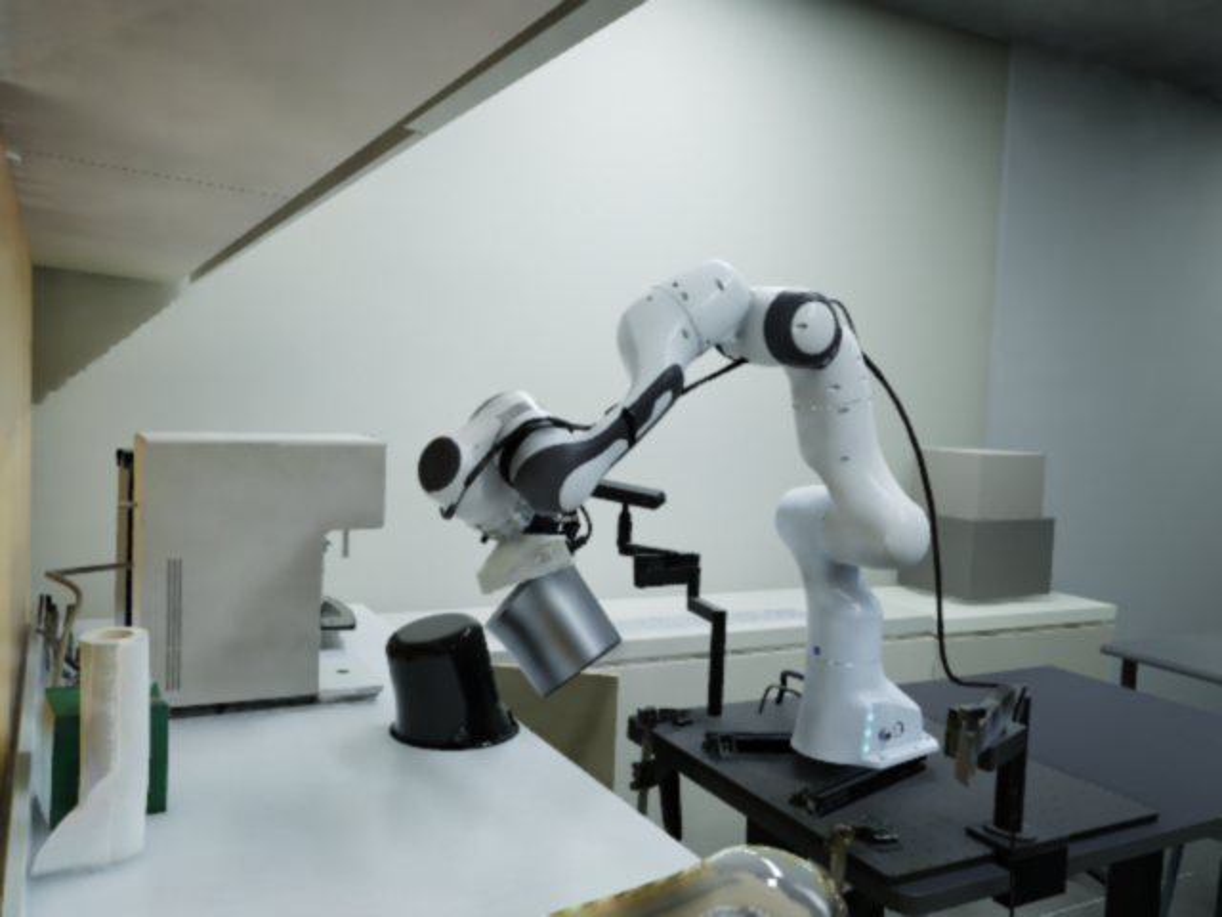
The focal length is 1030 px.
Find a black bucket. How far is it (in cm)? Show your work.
Location: (463, 677)
Endpoints: (448, 613), (455, 750)
Span in pixels = sqrt((455 - 448)^2 + (750 - 613)^2) = 137 px
True span ≈ 18.1 cm
Distance from the camera = focal length * true span / span in pixels = 1030 * 18.1 / 137 = 136.1 cm
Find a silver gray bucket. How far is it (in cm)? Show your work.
Location: (541, 642)
Endpoints: (511, 655), (594, 596)
Span in pixels = sqrt((594 - 511)^2 + (655 - 596)^2) = 102 px
True span ≈ 14.6 cm
Distance from the camera = focal length * true span / span in pixels = 1030 * 14.6 / 102 = 147.4 cm
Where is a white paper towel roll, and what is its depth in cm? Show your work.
Location: (119, 732)
Endpoints: (83, 870), (137, 626)
Span in pixels = sqrt((137 - 83)^2 + (870 - 626)^2) = 250 px
True span ≈ 22.8 cm
Distance from the camera = focal length * true span / span in pixels = 1030 * 22.8 / 250 = 93.9 cm
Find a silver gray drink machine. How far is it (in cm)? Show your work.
Location: (212, 564)
Endpoints: (249, 710), (252, 433)
Span in pixels = sqrt((252 - 249)^2 + (710 - 433)^2) = 277 px
True span ≈ 38.8 cm
Distance from the camera = focal length * true span / span in pixels = 1030 * 38.8 / 277 = 144.3 cm
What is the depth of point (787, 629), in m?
2.735
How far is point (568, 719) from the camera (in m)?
2.089
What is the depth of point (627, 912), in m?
0.459
